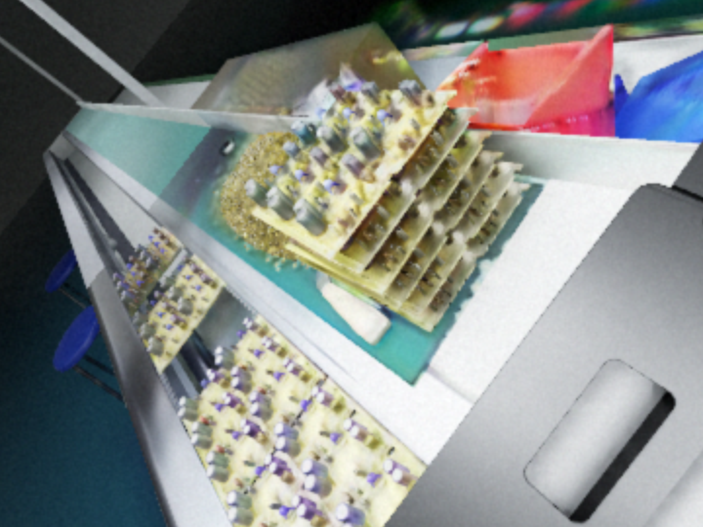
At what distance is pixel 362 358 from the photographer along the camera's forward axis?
43.2 cm

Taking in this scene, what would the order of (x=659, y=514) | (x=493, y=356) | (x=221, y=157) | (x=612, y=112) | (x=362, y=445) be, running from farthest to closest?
(x=221, y=157) → (x=612, y=112) → (x=362, y=445) → (x=493, y=356) → (x=659, y=514)

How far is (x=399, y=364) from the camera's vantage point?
40.3 cm

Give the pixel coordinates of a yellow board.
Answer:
(190,282)

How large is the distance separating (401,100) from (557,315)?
285mm

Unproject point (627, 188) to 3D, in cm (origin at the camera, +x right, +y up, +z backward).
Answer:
(18.9, 5.3, -35.4)

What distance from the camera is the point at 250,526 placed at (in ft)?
1.356

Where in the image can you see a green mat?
[172, 168]

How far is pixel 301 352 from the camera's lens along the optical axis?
489mm

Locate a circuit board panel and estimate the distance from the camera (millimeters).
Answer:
(266, 397), 474 millimeters

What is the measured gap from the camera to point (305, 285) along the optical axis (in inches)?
21.26

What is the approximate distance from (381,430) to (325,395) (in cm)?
5.6

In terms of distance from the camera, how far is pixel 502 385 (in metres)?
0.142

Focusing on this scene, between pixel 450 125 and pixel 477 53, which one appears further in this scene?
pixel 477 53

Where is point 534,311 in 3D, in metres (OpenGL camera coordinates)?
(0.124, -0.032, -0.352)

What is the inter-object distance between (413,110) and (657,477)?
0.295 m

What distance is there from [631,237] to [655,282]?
0.013m

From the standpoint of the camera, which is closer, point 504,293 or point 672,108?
point 504,293

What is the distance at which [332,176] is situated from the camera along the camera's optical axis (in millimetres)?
388

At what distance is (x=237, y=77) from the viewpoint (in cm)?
111.1
